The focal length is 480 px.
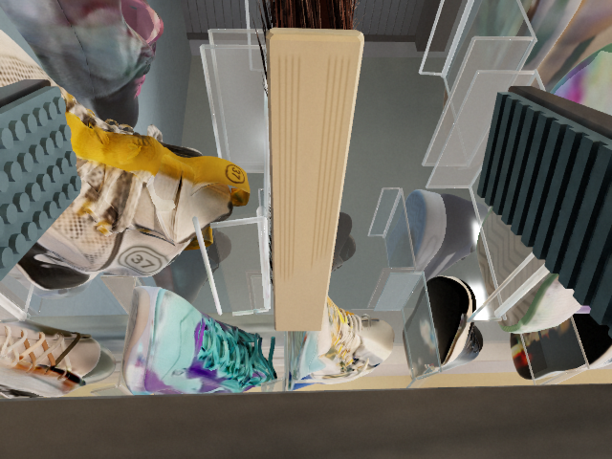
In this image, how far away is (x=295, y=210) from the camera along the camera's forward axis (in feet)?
0.744

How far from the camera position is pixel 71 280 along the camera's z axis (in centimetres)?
32.7

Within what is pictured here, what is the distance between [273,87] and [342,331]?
1.335 feet

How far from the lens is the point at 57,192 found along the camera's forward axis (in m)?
0.089

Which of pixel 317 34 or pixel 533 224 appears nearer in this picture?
pixel 533 224

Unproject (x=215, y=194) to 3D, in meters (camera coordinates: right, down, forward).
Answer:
(-0.054, -0.021, 0.285)

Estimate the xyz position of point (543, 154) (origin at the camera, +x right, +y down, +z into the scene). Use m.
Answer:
(0.039, -0.012, 0.079)

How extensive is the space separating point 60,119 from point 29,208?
0.021 metres

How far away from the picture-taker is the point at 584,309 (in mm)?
350

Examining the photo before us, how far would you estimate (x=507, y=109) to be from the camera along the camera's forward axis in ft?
0.298

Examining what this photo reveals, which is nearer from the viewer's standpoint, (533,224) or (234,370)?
(533,224)

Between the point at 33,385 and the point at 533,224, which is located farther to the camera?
the point at 33,385

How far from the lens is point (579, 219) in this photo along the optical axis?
70mm

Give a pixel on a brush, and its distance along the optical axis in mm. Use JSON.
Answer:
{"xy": [320, 101], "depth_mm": 178}

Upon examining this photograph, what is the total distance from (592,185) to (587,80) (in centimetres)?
23.1

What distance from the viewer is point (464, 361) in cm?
60.7

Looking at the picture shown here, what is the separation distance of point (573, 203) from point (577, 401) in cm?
5.6

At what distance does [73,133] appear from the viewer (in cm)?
25.3
